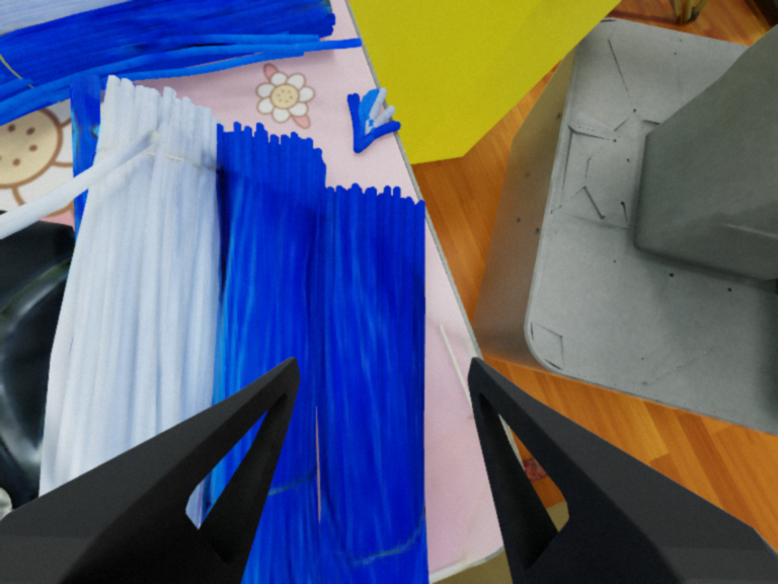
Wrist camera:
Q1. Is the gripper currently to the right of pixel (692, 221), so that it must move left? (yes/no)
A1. No

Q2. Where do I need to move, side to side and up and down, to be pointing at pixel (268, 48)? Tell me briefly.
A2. Adjust 9.3 cm left and 15.8 cm up.

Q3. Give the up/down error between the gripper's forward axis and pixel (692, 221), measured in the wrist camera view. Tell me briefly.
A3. 3.0 cm up in the tool frame.

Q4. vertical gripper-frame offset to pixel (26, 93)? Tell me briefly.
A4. About 12.8 cm up.

